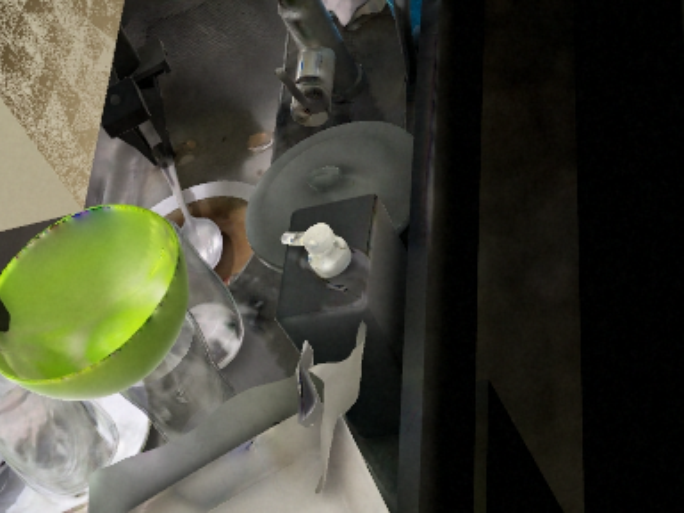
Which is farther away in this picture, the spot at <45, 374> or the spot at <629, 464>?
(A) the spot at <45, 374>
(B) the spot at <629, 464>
B

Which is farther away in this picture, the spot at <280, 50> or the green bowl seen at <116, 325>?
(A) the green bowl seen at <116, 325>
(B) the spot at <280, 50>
B

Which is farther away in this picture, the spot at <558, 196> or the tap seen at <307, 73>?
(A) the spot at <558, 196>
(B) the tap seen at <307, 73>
A

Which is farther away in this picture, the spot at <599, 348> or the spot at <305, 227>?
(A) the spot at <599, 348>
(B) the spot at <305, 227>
A

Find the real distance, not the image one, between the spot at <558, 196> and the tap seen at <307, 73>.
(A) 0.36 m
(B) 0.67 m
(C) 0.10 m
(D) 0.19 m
A

